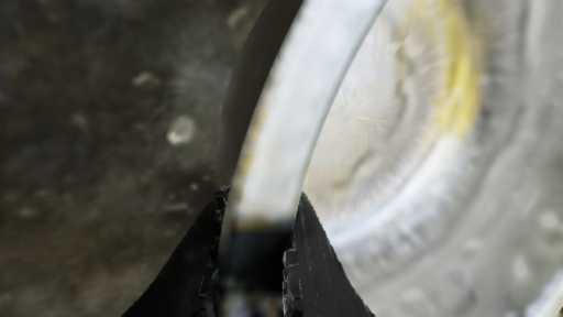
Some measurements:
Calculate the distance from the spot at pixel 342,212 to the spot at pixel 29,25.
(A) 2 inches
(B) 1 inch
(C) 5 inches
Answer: C
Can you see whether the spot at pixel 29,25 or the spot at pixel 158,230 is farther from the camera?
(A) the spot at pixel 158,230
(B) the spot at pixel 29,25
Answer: A
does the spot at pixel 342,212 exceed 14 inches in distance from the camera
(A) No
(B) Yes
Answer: A
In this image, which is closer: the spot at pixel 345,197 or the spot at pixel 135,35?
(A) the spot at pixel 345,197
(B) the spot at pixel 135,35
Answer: B
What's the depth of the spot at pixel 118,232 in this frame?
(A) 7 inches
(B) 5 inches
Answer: A
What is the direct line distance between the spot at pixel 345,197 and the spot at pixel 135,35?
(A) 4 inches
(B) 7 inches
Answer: A
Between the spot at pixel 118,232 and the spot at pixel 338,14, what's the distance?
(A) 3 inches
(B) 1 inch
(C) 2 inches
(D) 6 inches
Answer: D
